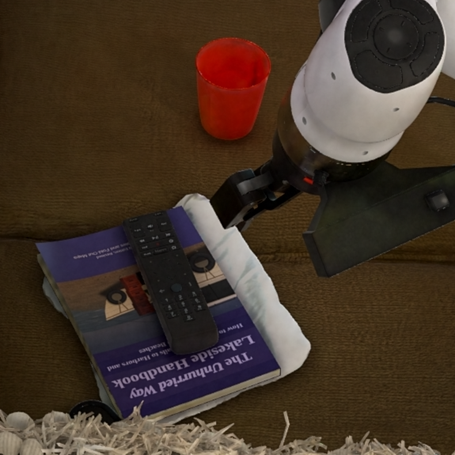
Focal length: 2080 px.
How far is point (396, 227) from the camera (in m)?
1.547
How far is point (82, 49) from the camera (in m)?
2.206
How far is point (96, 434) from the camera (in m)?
1.376
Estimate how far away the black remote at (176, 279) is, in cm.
199.3
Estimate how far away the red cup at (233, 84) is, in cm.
214.2
